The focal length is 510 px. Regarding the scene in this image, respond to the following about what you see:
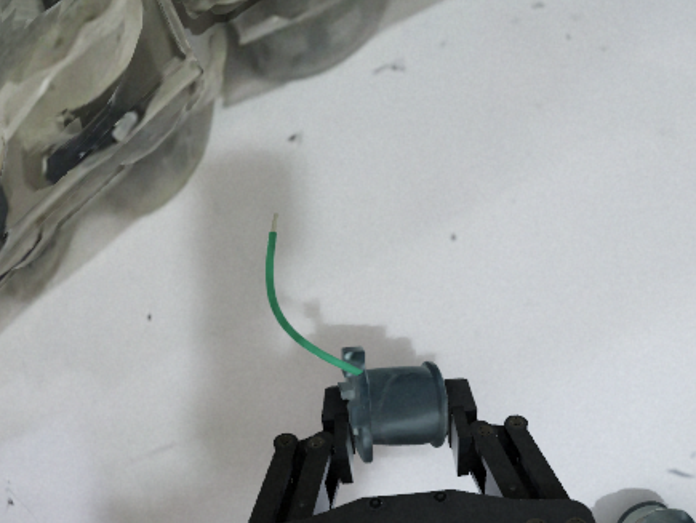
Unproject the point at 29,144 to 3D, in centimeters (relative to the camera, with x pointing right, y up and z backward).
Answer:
(-18.5, 6.8, -25.1)

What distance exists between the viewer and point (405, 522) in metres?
0.111

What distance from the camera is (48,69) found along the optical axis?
275 mm

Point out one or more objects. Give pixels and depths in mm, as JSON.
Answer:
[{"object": "dark flanged cylinder", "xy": [372, 407], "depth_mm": 153}]

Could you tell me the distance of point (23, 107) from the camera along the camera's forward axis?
263 mm

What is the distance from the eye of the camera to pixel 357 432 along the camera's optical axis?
162mm

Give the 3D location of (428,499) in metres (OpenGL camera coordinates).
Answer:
(0.019, -0.060, -0.117)

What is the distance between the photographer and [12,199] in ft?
0.809

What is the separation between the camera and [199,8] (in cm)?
25.0

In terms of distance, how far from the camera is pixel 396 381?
0.158 m

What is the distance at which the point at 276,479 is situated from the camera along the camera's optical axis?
0.434 ft

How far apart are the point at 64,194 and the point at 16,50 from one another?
4.78 inches
